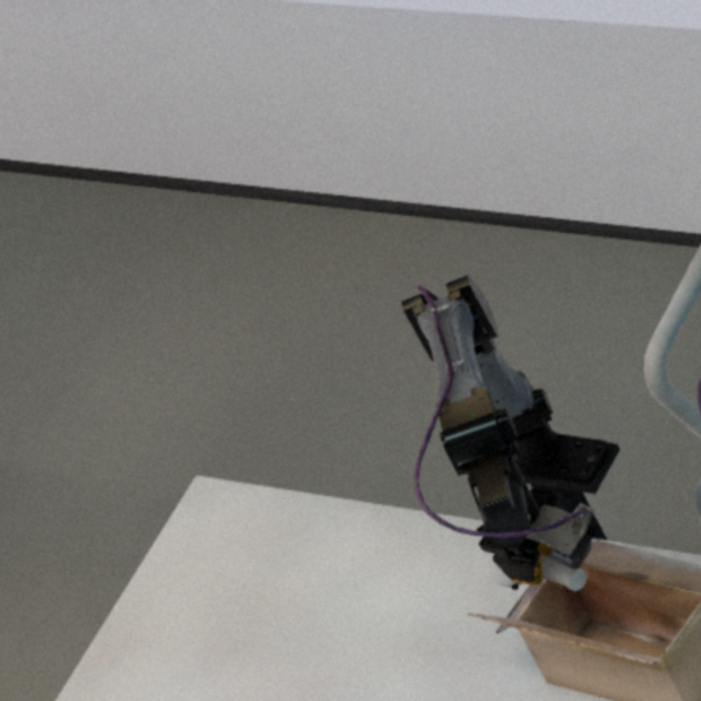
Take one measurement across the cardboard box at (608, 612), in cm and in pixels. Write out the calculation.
True span ≈ 19.7 cm
Edge pixels: (588, 694), (625, 546)
Span in pixels = √((625 - 588)² + (694 - 546)²) = 153 px
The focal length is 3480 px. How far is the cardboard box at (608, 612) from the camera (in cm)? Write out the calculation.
Distance = focal length · true span / span in pixels = 3480 · 19.7 / 153 = 448.1 cm
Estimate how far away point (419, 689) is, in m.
4.575
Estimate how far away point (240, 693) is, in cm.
469.2
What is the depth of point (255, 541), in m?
4.878
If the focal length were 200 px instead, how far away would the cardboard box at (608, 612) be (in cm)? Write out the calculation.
Distance = focal length · true span / span in pixels = 200 · 19.7 / 153 = 25.8 cm
